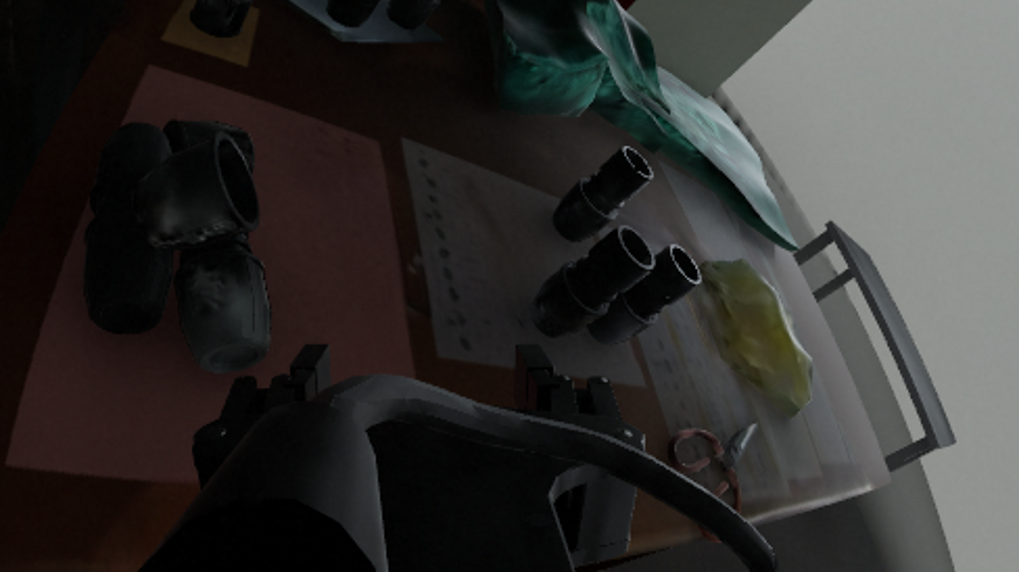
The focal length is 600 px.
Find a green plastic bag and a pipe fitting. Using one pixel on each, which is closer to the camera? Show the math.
Green plastic bag: at (539, 42), depth: about 52.3 cm
Pipe fitting: at (224, 314), depth: about 25.6 cm
Comparison: 25.6 < 52.3
Answer: pipe fitting
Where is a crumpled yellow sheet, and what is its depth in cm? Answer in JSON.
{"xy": [736, 316], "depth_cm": 63.9}
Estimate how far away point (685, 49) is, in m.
0.919
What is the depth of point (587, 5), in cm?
59.8
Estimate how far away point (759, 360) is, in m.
0.599
